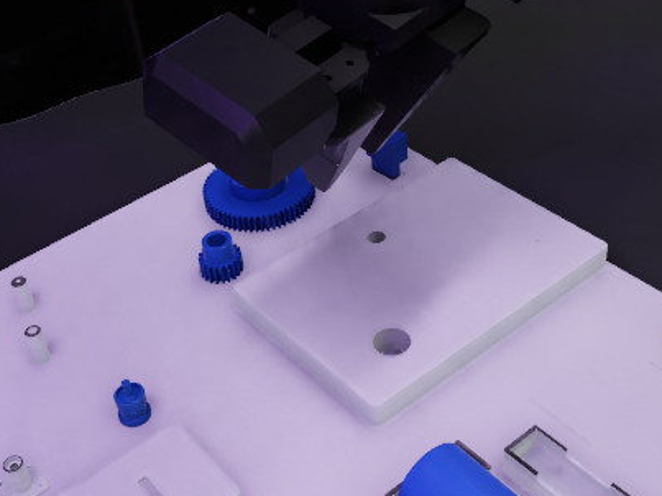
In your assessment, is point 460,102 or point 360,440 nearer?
point 360,440

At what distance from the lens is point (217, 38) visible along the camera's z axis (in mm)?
343

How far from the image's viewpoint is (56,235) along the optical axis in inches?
22.09

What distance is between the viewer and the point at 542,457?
41.0cm

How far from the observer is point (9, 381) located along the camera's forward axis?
18.40 inches

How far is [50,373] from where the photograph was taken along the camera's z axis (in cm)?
46.9

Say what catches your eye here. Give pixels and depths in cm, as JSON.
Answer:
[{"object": "small blue stepped cylinder", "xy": [130, 411], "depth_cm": 43.4}, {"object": "small blue gear", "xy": [212, 257], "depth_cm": 50.1}]

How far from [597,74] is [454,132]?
107mm

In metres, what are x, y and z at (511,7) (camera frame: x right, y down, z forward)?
(0.128, -0.170, 0.719)

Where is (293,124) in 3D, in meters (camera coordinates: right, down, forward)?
(-0.012, -0.041, 0.329)

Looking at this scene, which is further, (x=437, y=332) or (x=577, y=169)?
(x=577, y=169)

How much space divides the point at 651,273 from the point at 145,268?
25.4cm

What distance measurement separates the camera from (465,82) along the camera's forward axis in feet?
2.125

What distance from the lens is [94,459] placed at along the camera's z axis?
42.9 cm

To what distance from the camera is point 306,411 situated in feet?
1.445

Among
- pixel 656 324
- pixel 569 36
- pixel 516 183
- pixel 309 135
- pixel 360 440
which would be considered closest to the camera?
pixel 309 135

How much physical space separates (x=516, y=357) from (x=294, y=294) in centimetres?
10.6

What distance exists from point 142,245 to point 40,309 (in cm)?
6.6
